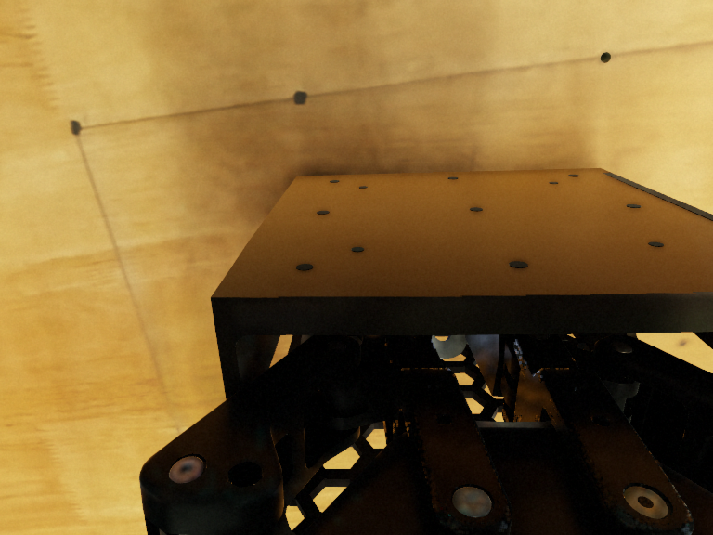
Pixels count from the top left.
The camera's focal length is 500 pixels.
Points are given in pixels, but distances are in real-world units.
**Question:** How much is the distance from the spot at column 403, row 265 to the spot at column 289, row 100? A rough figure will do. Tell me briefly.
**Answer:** Around 5 in.

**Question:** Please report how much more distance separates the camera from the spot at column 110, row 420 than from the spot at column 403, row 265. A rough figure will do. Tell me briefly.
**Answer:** Close to 6 in.

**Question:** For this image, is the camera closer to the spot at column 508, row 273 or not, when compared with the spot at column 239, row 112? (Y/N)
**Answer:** Y

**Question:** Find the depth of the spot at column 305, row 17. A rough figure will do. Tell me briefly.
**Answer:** 8 in or so.

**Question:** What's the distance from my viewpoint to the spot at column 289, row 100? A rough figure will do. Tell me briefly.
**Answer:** 9 in, roughly.

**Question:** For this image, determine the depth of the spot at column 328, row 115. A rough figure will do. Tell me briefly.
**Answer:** Around 9 in.

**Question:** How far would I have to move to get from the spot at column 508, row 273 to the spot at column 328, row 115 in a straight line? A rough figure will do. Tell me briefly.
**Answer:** About 5 in.

